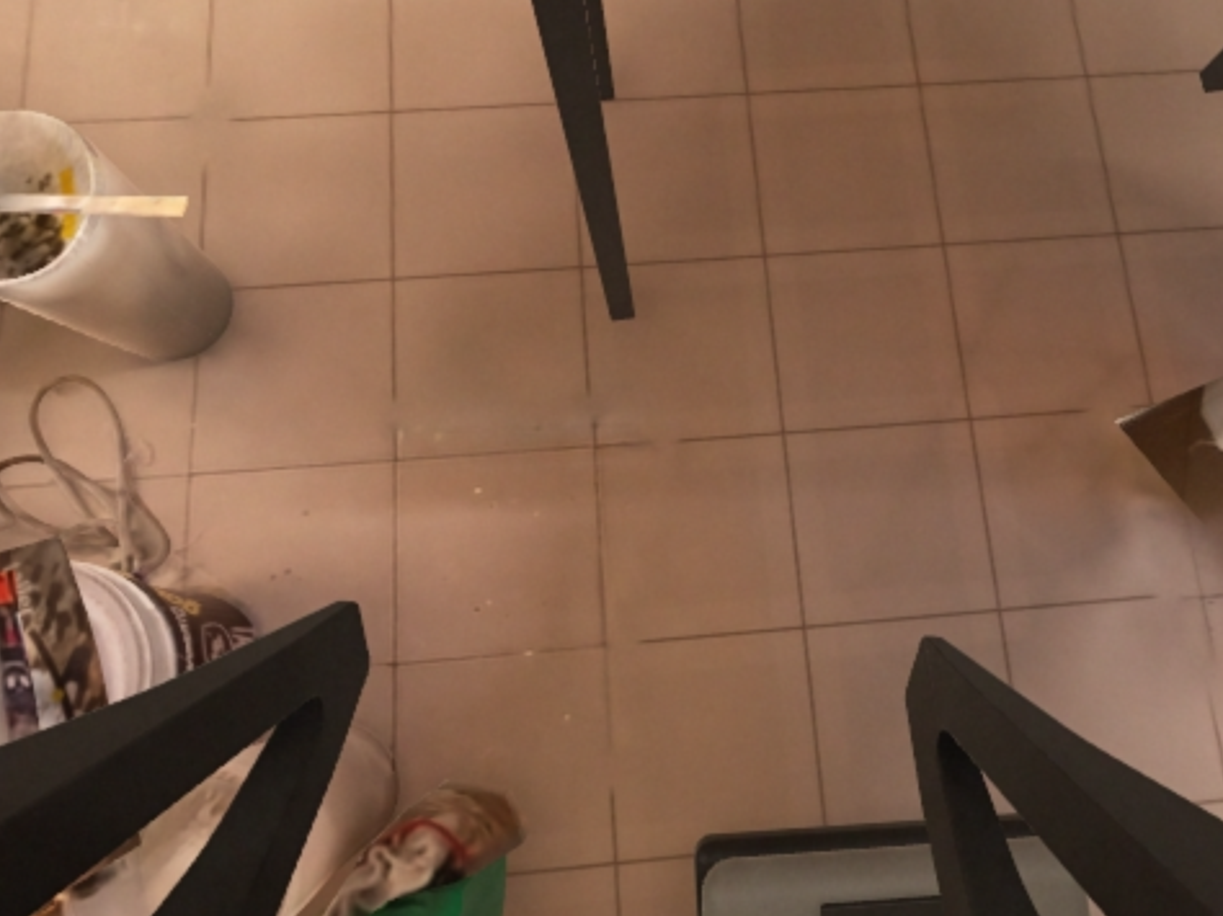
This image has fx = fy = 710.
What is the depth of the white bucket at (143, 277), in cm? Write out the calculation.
Real size ≈ 23.1 cm
Opposite edges: (26, 309), (92, 144)
Size in the image = √((92 − 26)² + (309 − 144)²) = 178 px
Distance from the camera = focal length × real size ÷ size in the image = 710 × 23.1 ÷ 178 = 92.1 cm
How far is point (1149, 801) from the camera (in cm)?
7.0
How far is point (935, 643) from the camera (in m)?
0.109
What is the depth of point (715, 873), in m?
0.861
